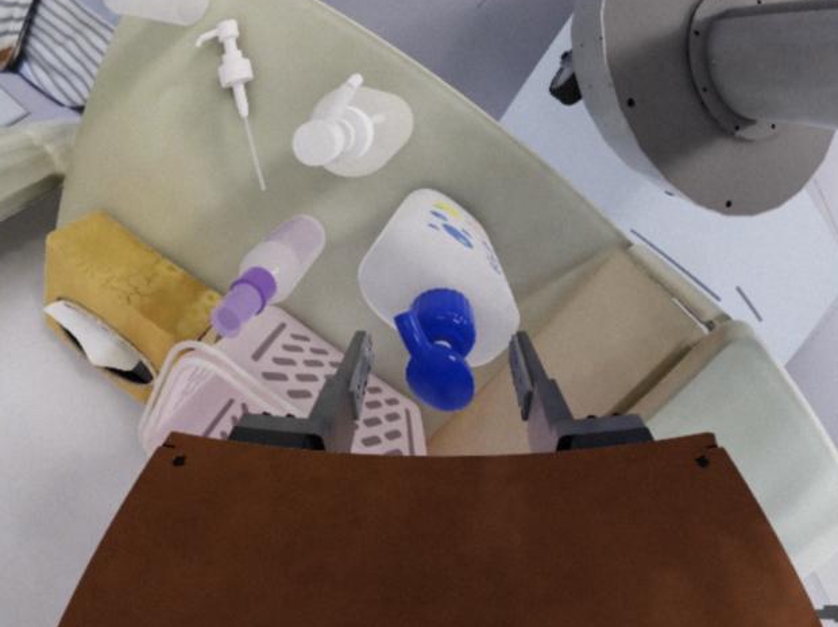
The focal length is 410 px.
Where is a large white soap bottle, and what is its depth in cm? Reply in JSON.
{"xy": [443, 239], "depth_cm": 19.6}
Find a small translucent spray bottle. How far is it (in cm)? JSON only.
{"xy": [278, 250], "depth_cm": 23.8}
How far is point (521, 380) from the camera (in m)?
0.145
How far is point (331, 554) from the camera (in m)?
0.066
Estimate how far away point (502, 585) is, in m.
0.061
